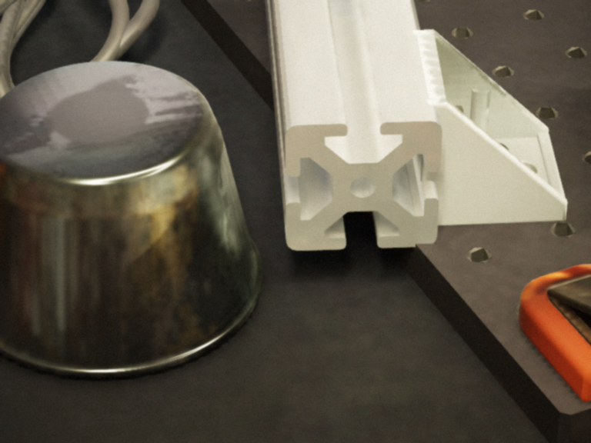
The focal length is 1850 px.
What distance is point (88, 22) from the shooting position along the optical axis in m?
0.607

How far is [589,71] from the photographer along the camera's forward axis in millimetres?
555

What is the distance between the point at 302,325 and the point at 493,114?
85 millimetres

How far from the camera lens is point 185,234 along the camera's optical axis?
456 mm

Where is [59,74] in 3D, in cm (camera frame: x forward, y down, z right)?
(48.0, -3.8, -6.1)

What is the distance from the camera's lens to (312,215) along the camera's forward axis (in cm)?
48.2

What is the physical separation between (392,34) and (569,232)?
7.1 centimetres

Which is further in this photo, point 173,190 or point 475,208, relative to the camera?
point 475,208

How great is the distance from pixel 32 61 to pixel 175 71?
0.153ft

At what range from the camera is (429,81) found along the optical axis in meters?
0.480

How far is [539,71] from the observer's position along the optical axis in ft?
1.822

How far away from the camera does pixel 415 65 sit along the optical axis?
486mm

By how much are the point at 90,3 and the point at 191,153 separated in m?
0.179

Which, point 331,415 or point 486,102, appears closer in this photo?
point 331,415

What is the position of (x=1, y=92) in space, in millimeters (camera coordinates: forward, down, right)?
(555, -39, -88)

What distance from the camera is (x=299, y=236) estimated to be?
1.589 feet

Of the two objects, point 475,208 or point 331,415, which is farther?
point 475,208
